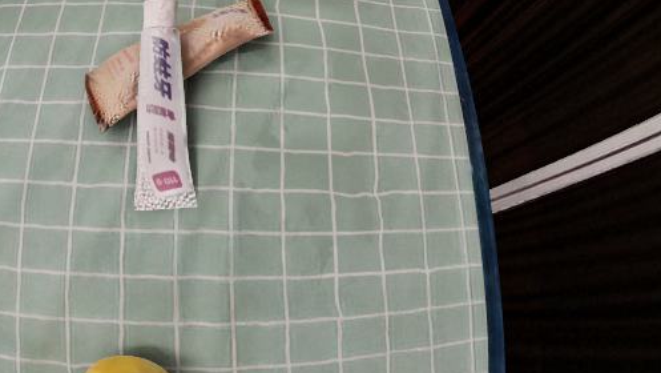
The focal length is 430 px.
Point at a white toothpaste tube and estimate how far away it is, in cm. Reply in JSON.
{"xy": [165, 112], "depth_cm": 34.3}
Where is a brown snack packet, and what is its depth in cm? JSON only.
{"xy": [230, 27], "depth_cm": 38.0}
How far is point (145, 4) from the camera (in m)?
0.331
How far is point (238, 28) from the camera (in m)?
0.383
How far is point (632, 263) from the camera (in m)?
0.355
